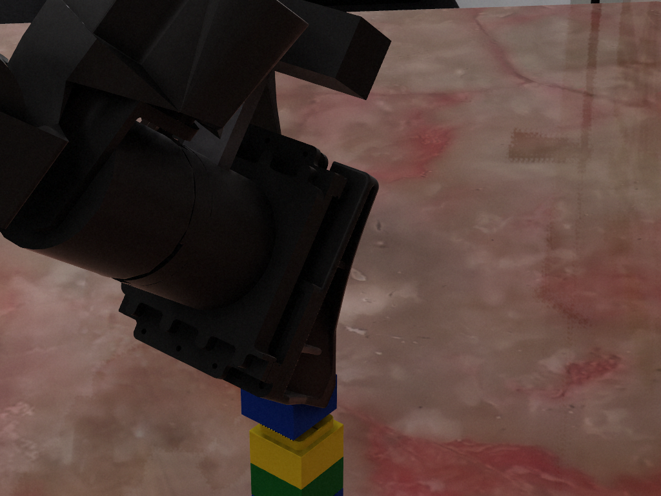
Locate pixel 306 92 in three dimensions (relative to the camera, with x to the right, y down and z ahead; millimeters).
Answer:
(-21, -137, 1227)

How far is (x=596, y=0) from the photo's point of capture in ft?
5.652

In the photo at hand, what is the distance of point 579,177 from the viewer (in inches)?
42.71

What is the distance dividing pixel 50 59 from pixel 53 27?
0.014 metres

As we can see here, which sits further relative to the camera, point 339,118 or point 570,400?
point 339,118

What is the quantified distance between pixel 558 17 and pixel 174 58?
98.4 cm

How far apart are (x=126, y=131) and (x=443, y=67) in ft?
2.767

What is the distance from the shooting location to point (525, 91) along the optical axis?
1.230m

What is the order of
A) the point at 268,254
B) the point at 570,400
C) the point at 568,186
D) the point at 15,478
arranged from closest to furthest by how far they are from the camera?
the point at 268,254 < the point at 15,478 < the point at 570,400 < the point at 568,186

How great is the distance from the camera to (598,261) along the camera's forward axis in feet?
3.195

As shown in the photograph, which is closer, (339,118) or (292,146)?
(292,146)

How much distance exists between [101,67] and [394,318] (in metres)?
0.487

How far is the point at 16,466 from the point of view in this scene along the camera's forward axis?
77.7cm

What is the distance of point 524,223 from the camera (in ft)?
3.348

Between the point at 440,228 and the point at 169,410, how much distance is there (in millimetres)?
282

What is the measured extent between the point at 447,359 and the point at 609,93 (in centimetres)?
44.7

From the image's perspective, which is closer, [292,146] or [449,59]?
[292,146]

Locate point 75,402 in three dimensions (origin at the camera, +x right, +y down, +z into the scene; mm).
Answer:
(-152, 92, 829)

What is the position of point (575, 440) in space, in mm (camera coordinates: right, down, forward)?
(141, 111, 798)

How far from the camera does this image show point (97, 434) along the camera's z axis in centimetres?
80.2

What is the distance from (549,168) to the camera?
109.8 centimetres

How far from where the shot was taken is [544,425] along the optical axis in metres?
0.810

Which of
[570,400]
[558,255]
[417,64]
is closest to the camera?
[570,400]
